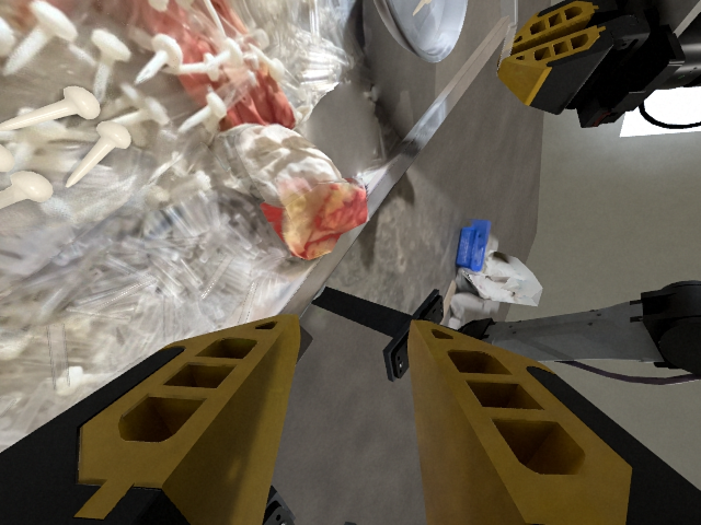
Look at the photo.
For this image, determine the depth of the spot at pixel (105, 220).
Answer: ~17.7 cm
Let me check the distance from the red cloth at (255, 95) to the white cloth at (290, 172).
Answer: ~6.6 cm
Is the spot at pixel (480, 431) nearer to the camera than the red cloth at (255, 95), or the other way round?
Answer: the spot at pixel (480, 431)
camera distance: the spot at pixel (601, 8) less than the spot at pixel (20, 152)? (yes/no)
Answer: no
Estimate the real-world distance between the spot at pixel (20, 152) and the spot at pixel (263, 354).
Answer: ~18.6 cm
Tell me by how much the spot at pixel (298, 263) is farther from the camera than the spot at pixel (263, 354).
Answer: ~23.5 cm
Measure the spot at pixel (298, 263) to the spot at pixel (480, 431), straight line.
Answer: ~26.9 cm
